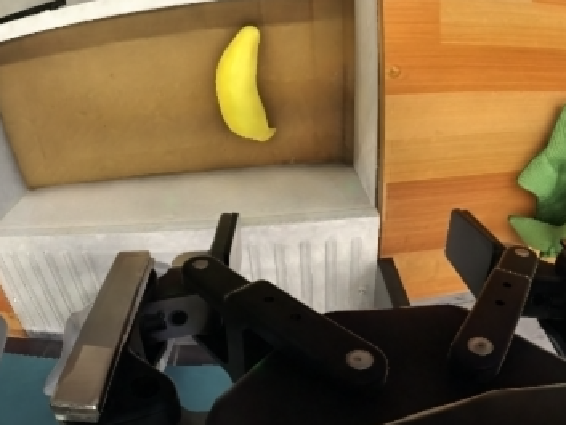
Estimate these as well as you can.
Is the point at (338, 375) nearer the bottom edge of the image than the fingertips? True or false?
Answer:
true
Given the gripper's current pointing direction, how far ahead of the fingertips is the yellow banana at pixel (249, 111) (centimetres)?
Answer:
15.3
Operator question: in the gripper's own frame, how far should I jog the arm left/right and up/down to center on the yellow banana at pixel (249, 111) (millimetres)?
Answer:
left: 50 / up: 20
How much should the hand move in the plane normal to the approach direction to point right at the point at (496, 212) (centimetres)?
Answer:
right: 13.7 / down: 4.2
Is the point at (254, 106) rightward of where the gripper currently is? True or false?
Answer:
false
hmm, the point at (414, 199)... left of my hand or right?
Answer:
right
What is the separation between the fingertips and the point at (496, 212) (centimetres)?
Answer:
17.3
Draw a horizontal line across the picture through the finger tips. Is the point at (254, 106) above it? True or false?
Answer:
true
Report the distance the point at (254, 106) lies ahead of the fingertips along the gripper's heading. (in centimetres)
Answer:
15.6
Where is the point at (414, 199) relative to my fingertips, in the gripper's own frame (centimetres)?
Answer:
right: 6.6 / down: 2.9 / forward: 9.4
